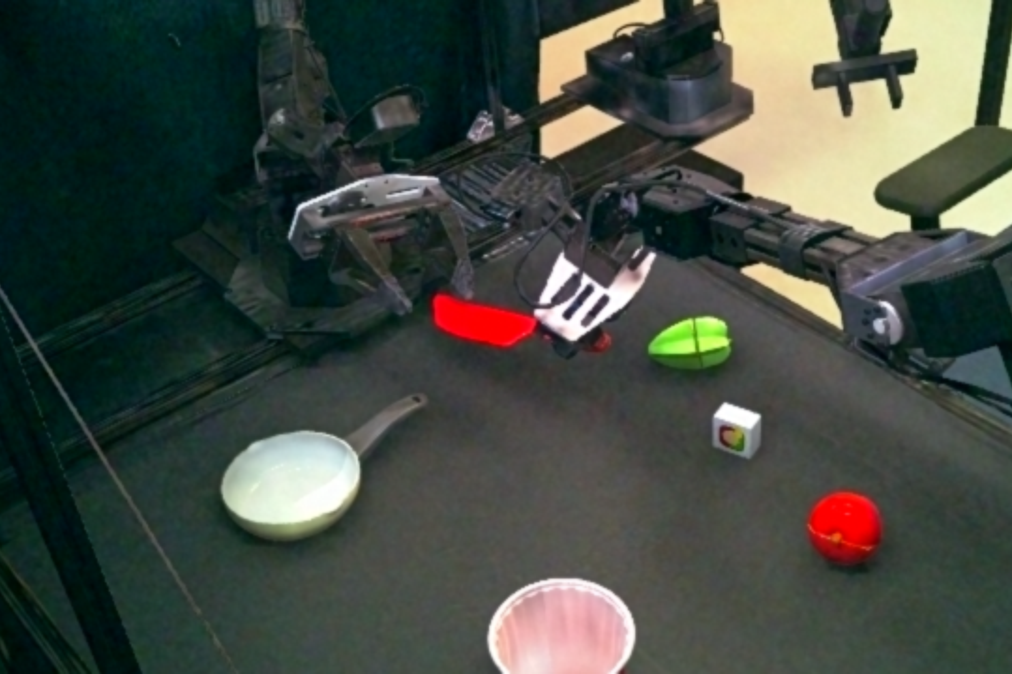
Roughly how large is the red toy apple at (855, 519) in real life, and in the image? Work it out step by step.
Real size ≈ 5.4 cm
Opposite edges: (815, 508), (882, 528)
Size in the image = √((882 - 815)² + (528 - 508)²) = 70 px
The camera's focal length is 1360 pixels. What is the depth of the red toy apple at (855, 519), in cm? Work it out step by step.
Depth = focal length × real size / size in the image = 1360 × 5.4 / 70 = 104.9 cm
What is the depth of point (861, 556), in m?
1.076
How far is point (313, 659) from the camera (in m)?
1.062
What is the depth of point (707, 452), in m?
1.217
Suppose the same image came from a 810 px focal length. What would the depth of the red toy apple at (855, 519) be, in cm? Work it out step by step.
Depth = focal length × real size / size in the image = 810 × 5.4 / 70 = 62.5 cm
